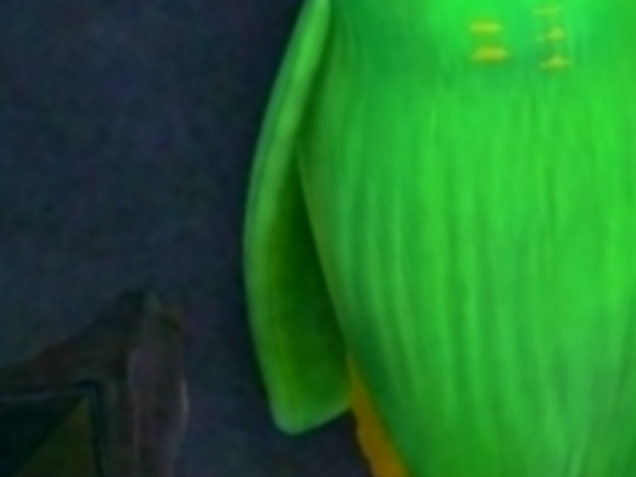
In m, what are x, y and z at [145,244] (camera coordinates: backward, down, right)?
(-0.169, 0.001, -0.017)

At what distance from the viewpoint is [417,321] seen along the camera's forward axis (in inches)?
5.05

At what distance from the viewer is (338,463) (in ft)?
0.58

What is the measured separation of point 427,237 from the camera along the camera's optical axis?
12.7 cm

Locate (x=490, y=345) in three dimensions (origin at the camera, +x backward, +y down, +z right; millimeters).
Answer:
(-126, 8, 13)

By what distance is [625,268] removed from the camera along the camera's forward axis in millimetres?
124

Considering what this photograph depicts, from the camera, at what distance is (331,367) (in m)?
0.16

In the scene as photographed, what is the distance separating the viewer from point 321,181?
135 mm

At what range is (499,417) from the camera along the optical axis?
0.418 feet

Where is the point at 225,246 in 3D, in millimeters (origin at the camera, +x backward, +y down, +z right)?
(-169, 1, -9)

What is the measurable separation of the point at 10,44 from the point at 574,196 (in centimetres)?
6.4

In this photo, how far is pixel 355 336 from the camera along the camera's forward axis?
0.13m

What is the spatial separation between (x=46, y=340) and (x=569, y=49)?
7.2 cm

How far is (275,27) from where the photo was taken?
16.2 cm
